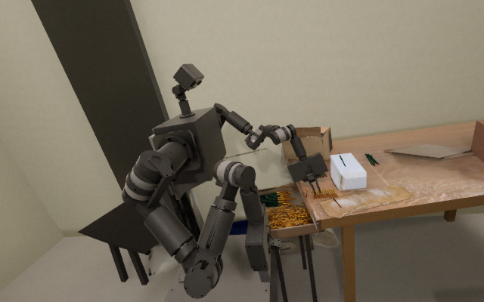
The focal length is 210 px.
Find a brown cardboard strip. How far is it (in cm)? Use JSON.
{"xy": [362, 199], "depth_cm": 91.0}
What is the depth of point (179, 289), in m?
1.19
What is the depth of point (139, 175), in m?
0.55
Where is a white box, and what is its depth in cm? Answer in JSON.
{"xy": [345, 181], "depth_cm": 98.7}
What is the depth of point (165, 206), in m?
0.60
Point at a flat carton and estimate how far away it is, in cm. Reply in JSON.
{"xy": [417, 151], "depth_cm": 116.8}
